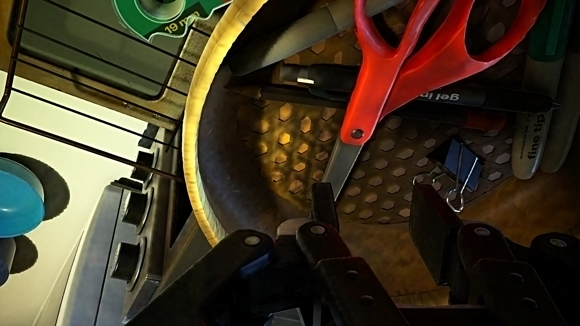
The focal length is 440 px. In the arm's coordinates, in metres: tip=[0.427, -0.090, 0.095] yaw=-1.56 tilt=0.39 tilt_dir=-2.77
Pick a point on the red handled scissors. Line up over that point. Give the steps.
Red handled scissors: at (418, 76)
Where the gripper would land: (329, 107)
Gap right in the image ≈ 0.036 m
Gap up in the image ≈ 0.024 m
Image right, in the arm's axes = (cos(yaw), sin(yaw)) = (cos(-1.56), sin(-1.56)) = (0.011, -1.000)
Image up, in the arm's axes = (-sin(yaw), cos(yaw)) = (1.000, 0.011)
Move = gap right × image right + gap up × image up = 0.036 × (0.011, -1.000) + 0.024 × (1.000, 0.011) = (0.024, -0.036) m
Goal = tip + move = (0.427, -0.090) + (0.024, -0.036) = (0.451, -0.126) m
Distance to move = √(0.024² + (-0.036)²) = 0.043 m
Lined up already (within 0.02 m)? 0.043 ≥ 0.02, so no
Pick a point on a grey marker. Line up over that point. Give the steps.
Grey marker: at (330, 18)
Where the gripper would land: (329, 107)
Gap right in the image ≈ -0.004 m
Gap up in the image ≈ 0.049 m
Image right, in the arm's axes = (cos(yaw), sin(yaw)) = (cos(-1.56), sin(-1.56)) = (0.011, -1.000)
Image up, in the arm's axes = (-sin(yaw), cos(yaw)) = (1.000, 0.011)
Move = gap right × image right + gap up × image up = -0.004 × (0.011, -1.000) + 0.049 × (1.000, 0.011) = (0.049, 0.005) m
Goal = tip + move = (0.427, -0.090) + (0.049, 0.005) = (0.476, -0.085) m
Distance to move = √(0.049² + 0.005²) = 0.049 m
Lined up already (within 0.02 m)? 0.049 ≥ 0.02, so no
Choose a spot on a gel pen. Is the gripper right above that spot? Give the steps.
Gel pen: at (481, 97)
Where the gripper would land: (329, 107)
Gap right in the image ≈ 0.073 m
Gap up in the image ≈ 0.008 m
Image right, in the arm's axes = (cos(yaw), sin(yaw)) = (cos(-1.56), sin(-1.56)) = (0.011, -1.000)
Image up, in the arm's axes = (-sin(yaw), cos(yaw)) = (1.000, 0.011)
Move = gap right × image right + gap up × image up = 0.073 × (0.011, -1.000) + 0.008 × (1.000, 0.011) = (0.009, -0.073) m
Goal = tip + move = (0.427, -0.090) + (0.009, -0.073) = (0.436, -0.163) m
Distance to move = √(0.009² + (-0.073)²) = 0.074 m
Lined up (within 0.02 m)? 0.074 ≥ 0.02, so no
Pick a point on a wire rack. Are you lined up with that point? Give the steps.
Wire rack: at (104, 153)
Where the gripper would land: (329, 107)
Gap right in the image ≈ -0.156 m
Gap up in the image ≈ -0.106 m
Image right, in the arm's axes = (cos(yaw), sin(yaw)) = (cos(-1.56), sin(-1.56)) = (0.011, -1.000)
Image up, in the arm's axes = (-sin(yaw), cos(yaw)) = (1.000, 0.011)
Move = gap right × image right + gap up × image up = -0.156 × (0.011, -1.000) + (-0.106) × (1.000, 0.011) = (-0.108, 0.155) m
Goal = tip + move = (0.427, -0.090) + (-0.108, 0.155) = (0.319, 0.065) m
Distance to move = √((-0.108)² + 0.155²) = 0.189 m
Lined up (within 0.02 m)? 0.189 ≥ 0.02, so no
